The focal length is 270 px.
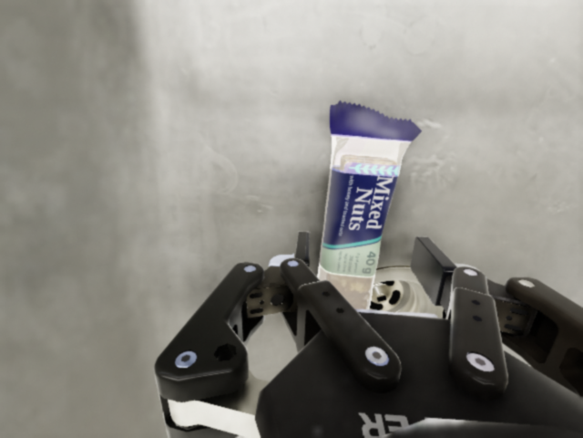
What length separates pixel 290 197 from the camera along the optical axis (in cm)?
16.9

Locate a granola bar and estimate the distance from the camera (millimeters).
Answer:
(355, 214), 150 millimeters

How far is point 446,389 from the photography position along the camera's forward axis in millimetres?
68

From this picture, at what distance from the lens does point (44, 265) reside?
113 millimetres

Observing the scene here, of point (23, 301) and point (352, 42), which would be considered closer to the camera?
point (23, 301)

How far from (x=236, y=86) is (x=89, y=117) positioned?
71 millimetres

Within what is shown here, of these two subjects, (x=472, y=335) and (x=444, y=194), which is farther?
(x=444, y=194)

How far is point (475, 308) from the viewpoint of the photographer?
0.284 feet

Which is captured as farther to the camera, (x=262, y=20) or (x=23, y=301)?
(x=262, y=20)

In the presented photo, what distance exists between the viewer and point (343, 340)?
0.074 meters

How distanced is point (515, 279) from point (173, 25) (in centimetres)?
19.5

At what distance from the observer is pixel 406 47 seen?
136 mm

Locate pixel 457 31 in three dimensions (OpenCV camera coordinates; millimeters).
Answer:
(80, -90, 132)

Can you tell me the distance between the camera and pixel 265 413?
64 mm

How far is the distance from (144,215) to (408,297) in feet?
0.737

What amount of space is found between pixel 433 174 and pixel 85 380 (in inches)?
8.44

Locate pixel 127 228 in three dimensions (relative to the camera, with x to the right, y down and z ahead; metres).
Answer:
(-0.092, 0.005, 0.154)

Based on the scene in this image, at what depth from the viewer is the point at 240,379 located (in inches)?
2.85
